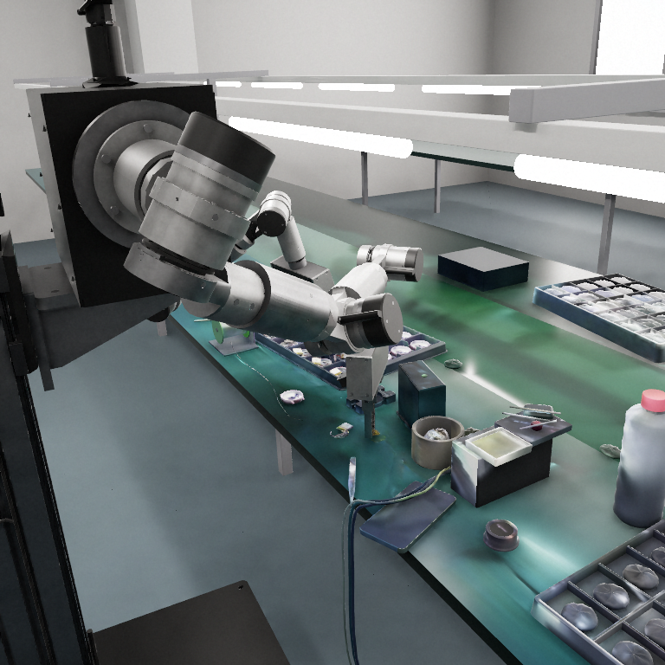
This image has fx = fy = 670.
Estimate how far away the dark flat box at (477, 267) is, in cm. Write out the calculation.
Actual span ~ 26.8 cm
Opposite edges: (438, 255), (522, 282)
Apparent span = sqrt((522 - 438)**2 + (282 - 255)**2) = 88 px
Depth = focal length * actual span / apparent span = 670 * 26.8 / 88 = 204.0 cm
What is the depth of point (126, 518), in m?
2.24
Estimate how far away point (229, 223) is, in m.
0.53
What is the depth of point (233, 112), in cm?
126.6
